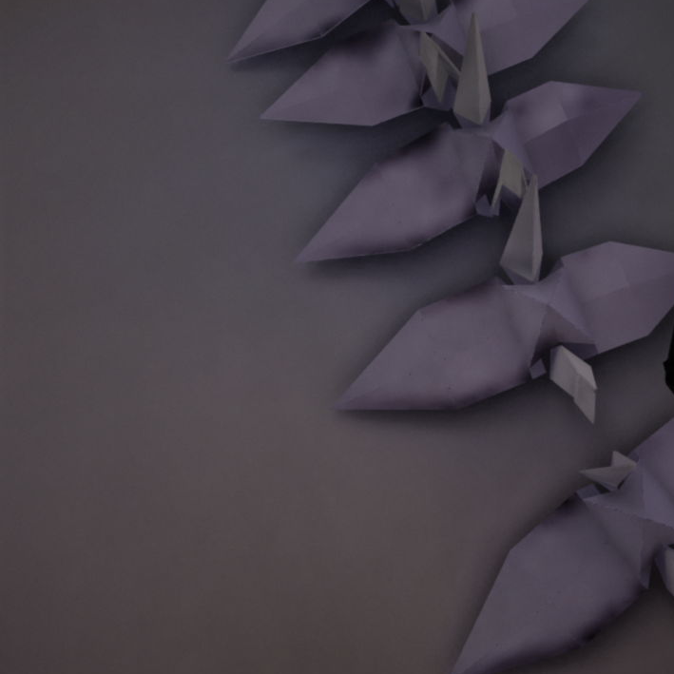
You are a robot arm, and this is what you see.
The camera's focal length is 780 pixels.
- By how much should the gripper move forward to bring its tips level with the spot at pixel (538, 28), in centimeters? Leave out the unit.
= 10.3
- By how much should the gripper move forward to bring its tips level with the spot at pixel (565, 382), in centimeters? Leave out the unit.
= 3.4
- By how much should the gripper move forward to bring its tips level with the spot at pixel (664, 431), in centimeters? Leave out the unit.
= 4.0
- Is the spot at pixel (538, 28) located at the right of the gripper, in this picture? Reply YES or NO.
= YES
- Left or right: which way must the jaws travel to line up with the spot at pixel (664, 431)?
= right
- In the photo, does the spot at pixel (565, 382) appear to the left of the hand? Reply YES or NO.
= NO
